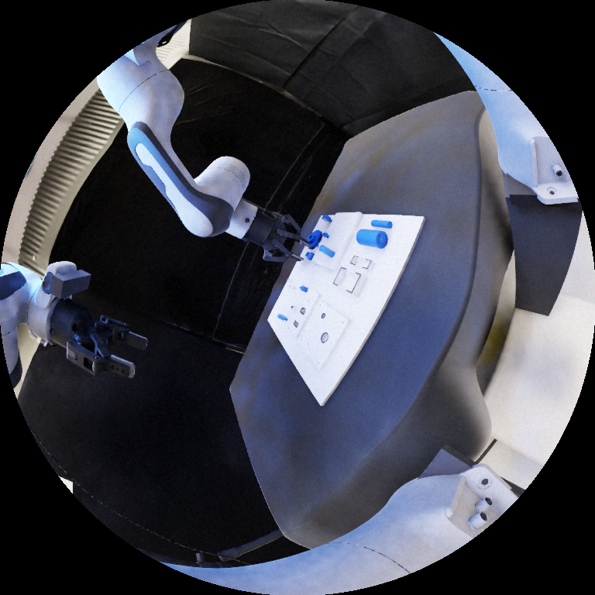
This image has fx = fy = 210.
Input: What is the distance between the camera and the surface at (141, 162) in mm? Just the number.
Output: 203
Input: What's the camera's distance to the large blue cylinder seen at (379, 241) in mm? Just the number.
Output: 338
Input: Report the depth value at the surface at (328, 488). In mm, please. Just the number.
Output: 242
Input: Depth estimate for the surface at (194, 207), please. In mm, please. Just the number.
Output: 275
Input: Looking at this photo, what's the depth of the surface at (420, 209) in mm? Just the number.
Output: 307
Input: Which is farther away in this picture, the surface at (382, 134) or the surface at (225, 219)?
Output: surface at (382, 134)
